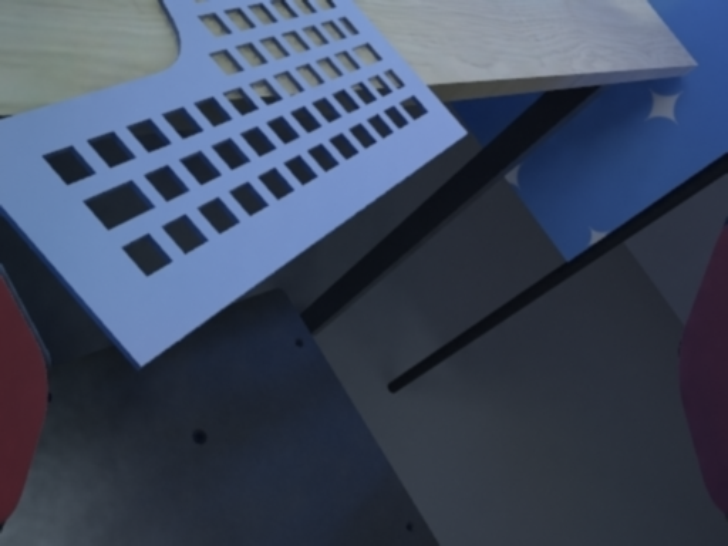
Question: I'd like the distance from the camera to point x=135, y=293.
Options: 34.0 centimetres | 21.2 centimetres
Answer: 21.2 centimetres

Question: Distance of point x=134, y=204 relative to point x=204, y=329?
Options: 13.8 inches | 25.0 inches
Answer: 25.0 inches

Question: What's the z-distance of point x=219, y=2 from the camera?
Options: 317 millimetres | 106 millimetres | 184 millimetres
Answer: 317 millimetres

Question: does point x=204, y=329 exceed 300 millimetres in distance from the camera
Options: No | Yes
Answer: Yes

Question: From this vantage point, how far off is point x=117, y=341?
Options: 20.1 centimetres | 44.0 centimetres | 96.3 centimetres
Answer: 20.1 centimetres

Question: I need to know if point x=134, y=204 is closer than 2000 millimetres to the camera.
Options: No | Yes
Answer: Yes

